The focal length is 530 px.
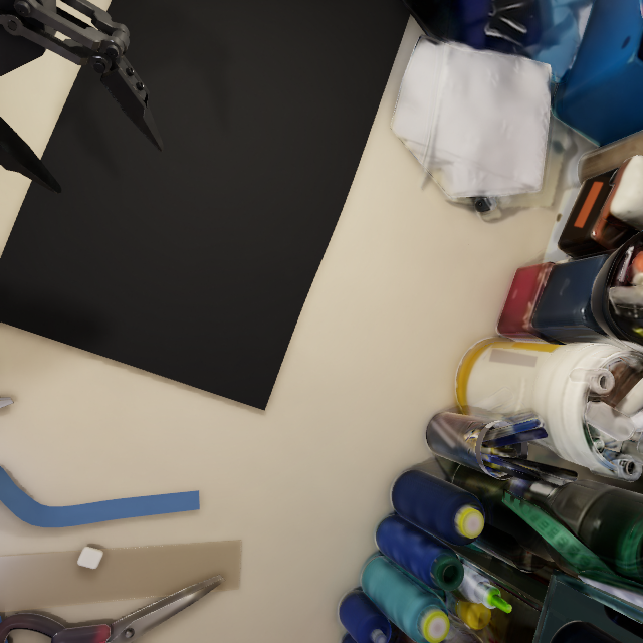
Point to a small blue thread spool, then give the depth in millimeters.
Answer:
(370, 621), 502 millimeters

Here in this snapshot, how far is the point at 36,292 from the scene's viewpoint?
0.467 m

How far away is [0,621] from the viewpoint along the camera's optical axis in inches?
17.47

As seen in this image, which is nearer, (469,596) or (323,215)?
(469,596)

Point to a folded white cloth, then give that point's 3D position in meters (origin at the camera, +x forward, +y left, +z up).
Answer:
(456, 121), at (0.591, -0.150, 0.223)

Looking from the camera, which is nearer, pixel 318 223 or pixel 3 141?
pixel 3 141

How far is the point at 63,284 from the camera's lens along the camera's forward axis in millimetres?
476

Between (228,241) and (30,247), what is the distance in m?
0.176

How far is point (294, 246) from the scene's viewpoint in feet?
1.815

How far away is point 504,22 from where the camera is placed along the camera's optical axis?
1.944 ft

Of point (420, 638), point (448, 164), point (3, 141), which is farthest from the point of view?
point (448, 164)

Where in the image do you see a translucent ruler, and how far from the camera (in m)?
[157, 562], 0.490 m

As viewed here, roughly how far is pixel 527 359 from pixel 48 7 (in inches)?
18.74

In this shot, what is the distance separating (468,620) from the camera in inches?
19.79

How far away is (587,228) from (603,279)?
116 mm

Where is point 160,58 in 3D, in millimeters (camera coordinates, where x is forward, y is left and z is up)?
(517, 157, 256)

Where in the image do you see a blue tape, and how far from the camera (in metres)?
[47,516], 0.461 metres

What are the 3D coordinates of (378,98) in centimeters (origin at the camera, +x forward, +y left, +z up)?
(59.6, -6.4, 25.0)

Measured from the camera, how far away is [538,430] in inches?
19.11

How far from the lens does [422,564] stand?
479mm

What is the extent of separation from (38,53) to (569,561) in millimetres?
508
